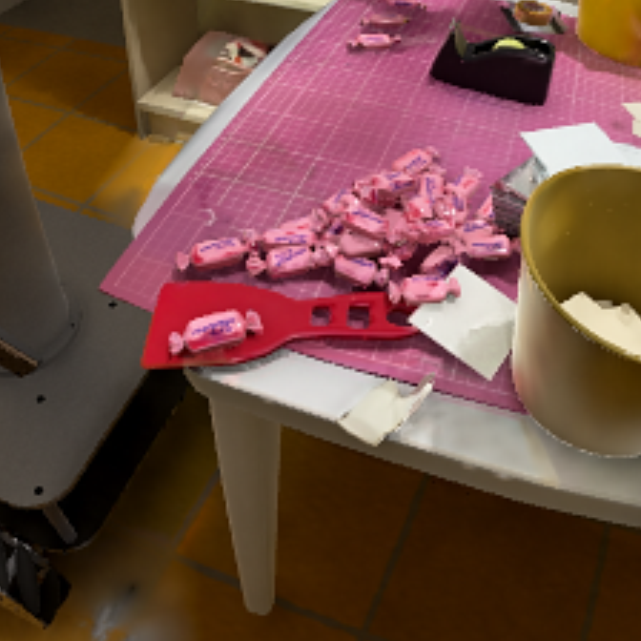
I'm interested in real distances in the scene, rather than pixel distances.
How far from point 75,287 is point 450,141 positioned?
67.8 centimetres

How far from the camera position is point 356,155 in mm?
583

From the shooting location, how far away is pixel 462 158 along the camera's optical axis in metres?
0.585

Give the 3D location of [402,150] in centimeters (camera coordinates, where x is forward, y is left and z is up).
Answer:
(59.1, -6.8, 14.4)

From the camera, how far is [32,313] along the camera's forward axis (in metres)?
0.907

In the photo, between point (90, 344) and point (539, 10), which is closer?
point (539, 10)

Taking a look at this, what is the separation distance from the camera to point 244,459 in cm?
65.2

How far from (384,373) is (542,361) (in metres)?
0.105

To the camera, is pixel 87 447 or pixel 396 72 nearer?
pixel 396 72

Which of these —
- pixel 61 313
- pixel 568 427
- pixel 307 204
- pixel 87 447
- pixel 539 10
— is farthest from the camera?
pixel 61 313

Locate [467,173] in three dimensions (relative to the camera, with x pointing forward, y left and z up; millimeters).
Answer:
(561, -119, 119)

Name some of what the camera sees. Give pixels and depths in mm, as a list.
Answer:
- red utensil (287, 316): 456 mm
- yellow bucket (630, 21): 670 mm
- paper scrap (390, 413): 413 mm
- paper sheet (485, 310): 462 mm
- pink candy (218, 336): 434 mm

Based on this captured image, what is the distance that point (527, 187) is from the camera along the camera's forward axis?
0.489m

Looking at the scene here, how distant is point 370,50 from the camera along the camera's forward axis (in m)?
0.703

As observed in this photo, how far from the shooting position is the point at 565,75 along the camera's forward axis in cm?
69.2

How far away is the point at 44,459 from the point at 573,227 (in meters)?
0.715

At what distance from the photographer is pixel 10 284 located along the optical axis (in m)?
0.851

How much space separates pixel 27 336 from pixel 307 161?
1.785 feet
